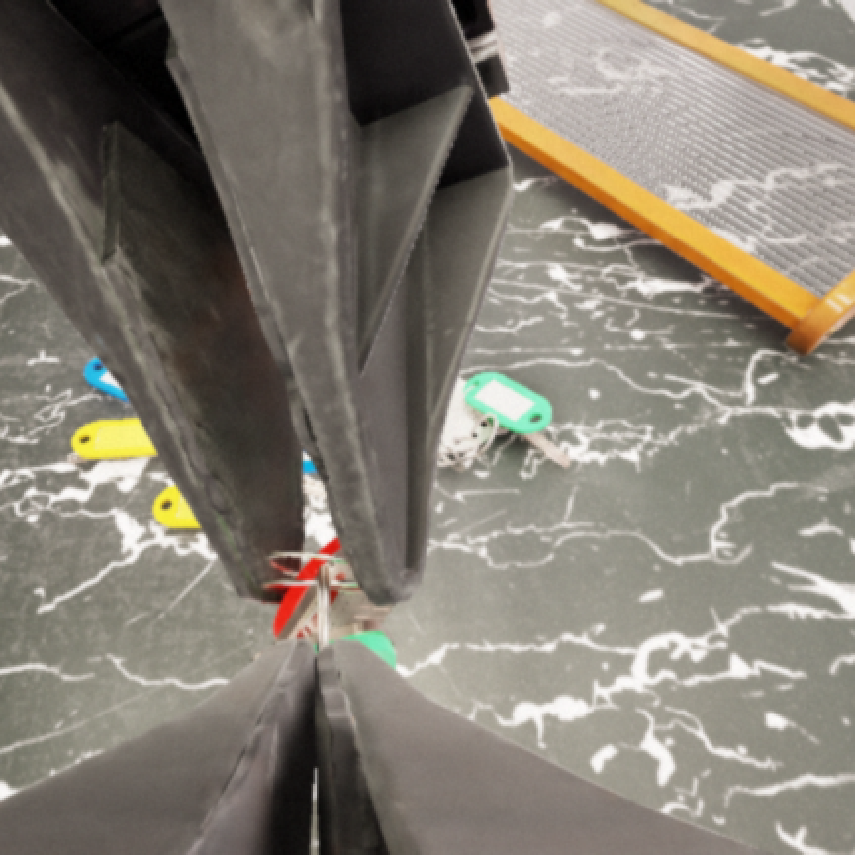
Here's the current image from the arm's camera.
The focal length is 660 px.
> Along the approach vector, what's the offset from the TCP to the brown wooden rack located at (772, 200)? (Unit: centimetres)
about 32.2 centimeters
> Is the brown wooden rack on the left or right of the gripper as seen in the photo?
right
